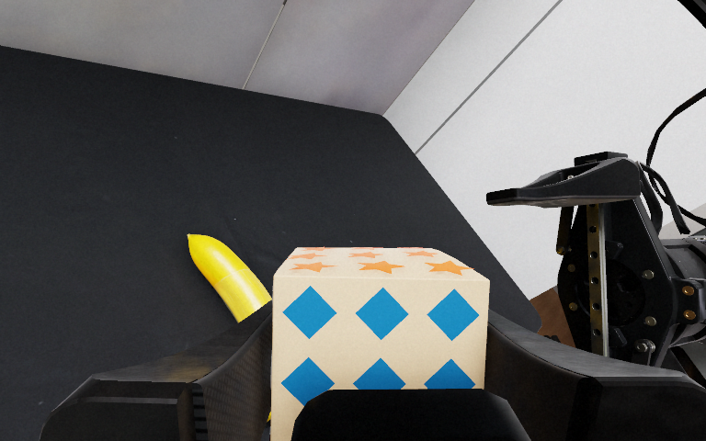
- Distance of the yellow banana near (208, 256) from the gripper fingertips in m? Round it.
- 0.25 m
